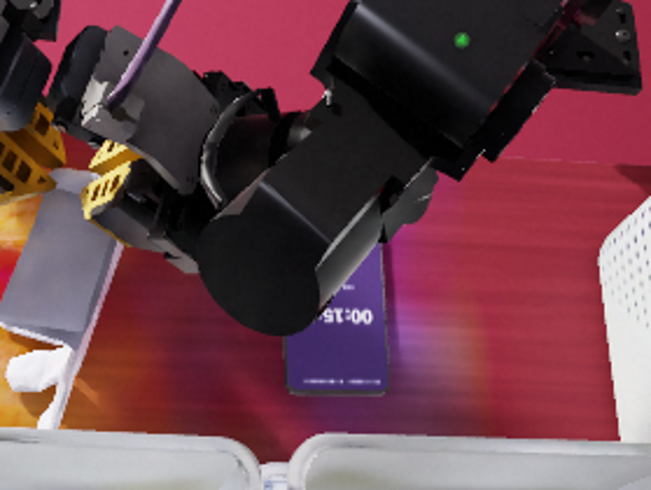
Tell me the distance from the viewpoint to the white glove at pixel x=50, y=257.
Roughly 55.4 centimetres
Distance from pixel x=619, y=260 to the white glove at pixel x=50, y=257?
Roughly 40.9 centimetres
Pixel x=362, y=29 — depth?
Roughly 40.9 centimetres
depth of pixel x=341, y=339
Roughly 72.8 centimetres
